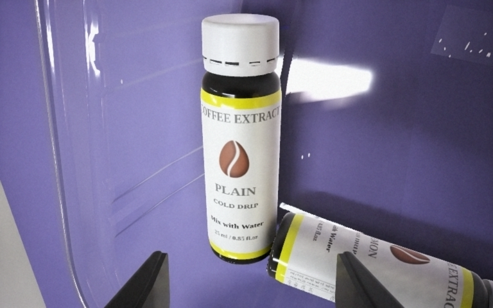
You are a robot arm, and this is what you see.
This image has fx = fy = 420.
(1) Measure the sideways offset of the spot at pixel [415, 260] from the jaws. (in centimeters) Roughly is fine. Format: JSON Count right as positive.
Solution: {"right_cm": 5}
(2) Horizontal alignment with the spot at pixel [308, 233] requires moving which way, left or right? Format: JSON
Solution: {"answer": "right"}
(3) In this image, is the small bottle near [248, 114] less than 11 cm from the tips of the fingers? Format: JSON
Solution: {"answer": true}
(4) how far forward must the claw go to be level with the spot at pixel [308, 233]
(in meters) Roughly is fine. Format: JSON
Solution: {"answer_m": 0.05}
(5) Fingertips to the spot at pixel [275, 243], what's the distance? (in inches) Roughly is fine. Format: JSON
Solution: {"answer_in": 2}
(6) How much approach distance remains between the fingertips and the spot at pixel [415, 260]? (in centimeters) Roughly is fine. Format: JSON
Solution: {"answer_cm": 4}
